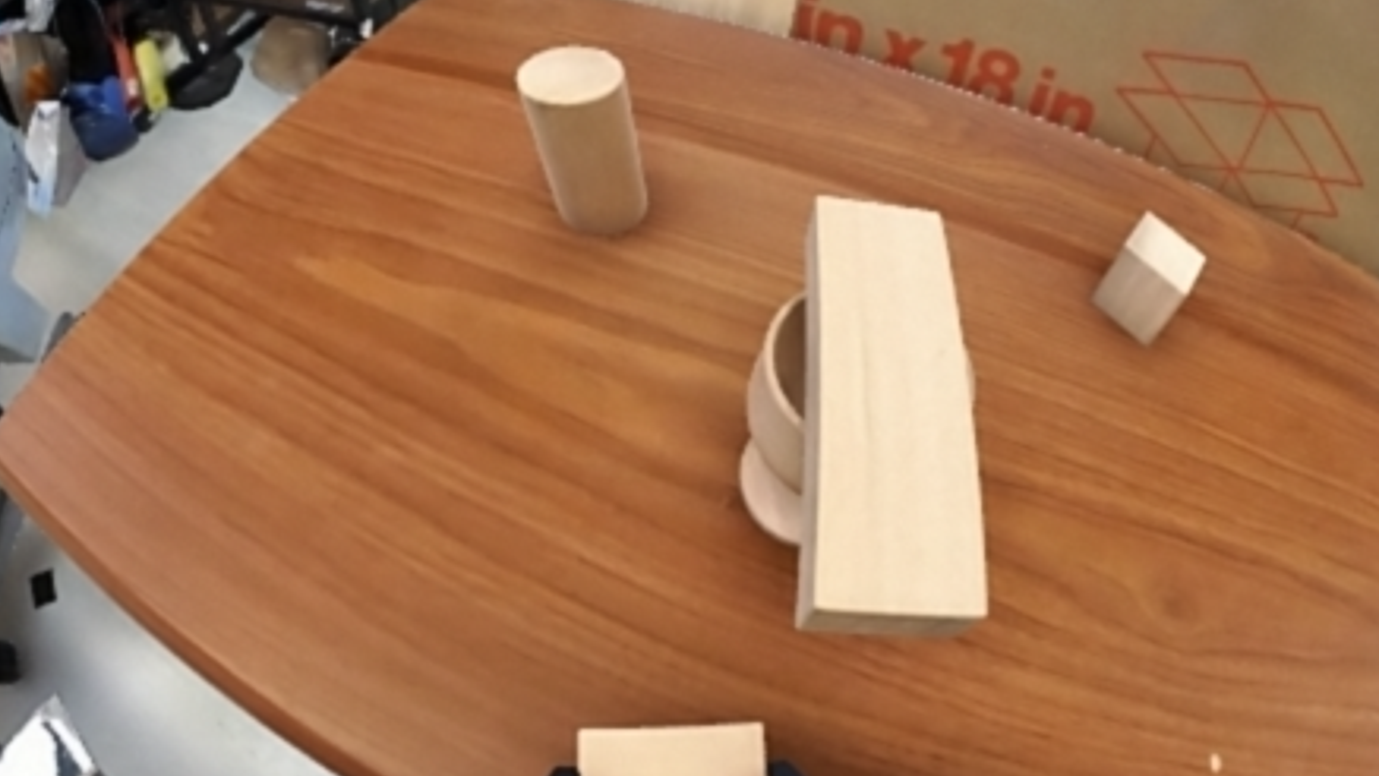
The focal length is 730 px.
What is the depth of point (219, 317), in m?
0.226
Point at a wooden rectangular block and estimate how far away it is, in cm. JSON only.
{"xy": [926, 544], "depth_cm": 10.6}
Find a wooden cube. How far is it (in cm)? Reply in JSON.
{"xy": [1150, 260], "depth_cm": 20.1}
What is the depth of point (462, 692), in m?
0.156
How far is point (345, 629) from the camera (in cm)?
16.5
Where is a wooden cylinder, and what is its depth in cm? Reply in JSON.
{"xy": [594, 162], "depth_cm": 21.5}
